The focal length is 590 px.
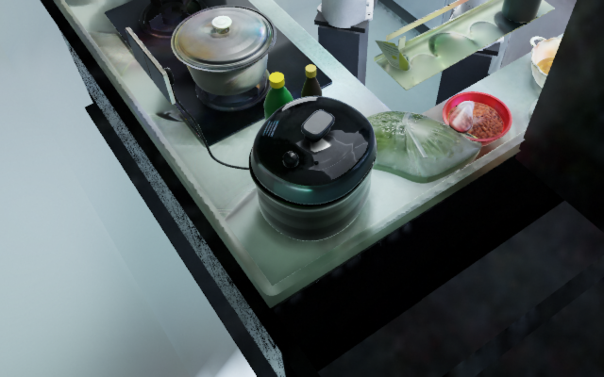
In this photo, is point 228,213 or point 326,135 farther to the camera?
point 228,213

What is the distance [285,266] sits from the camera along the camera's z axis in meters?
1.421

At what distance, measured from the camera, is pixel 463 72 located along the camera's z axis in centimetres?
190.4

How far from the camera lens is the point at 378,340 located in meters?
2.135

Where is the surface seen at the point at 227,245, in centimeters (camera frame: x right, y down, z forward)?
(-18.3, 14.1, 146.2)

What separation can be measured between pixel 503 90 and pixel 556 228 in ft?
2.941

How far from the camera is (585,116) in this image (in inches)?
53.29

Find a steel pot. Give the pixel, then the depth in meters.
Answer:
(233, 78), 1.617 meters

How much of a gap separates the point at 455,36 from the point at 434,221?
0.597 m

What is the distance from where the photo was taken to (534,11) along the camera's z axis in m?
1.164

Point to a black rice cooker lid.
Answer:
(312, 169)

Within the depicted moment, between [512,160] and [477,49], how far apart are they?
60.2cm

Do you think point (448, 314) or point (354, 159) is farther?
point (448, 314)

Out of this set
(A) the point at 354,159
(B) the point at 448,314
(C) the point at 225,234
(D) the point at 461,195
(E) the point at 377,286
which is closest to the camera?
(A) the point at 354,159

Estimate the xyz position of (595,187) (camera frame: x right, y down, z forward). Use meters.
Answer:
(0.709, -0.003, 1.435)

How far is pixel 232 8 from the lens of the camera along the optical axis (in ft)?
5.611

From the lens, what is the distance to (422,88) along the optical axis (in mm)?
2850

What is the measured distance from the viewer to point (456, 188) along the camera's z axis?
1537mm

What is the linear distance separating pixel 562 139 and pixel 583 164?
7.9 centimetres
